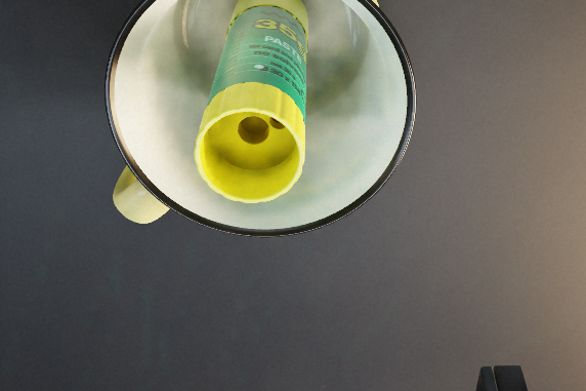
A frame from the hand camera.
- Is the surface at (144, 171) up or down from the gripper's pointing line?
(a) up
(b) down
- (b)
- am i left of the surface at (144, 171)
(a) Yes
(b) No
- (b)
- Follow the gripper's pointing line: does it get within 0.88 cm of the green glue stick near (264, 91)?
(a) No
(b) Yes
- (a)
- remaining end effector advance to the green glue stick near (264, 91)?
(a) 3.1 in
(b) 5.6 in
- (a)
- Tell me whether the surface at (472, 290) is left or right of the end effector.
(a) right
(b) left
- (a)
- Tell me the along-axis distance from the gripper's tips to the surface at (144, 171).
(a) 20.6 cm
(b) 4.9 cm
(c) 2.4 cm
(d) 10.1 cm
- (d)
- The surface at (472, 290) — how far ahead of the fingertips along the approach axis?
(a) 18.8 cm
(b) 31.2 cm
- (a)
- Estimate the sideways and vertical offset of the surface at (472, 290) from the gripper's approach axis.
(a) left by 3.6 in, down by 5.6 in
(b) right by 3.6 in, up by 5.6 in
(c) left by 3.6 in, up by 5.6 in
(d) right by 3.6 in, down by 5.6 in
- (d)
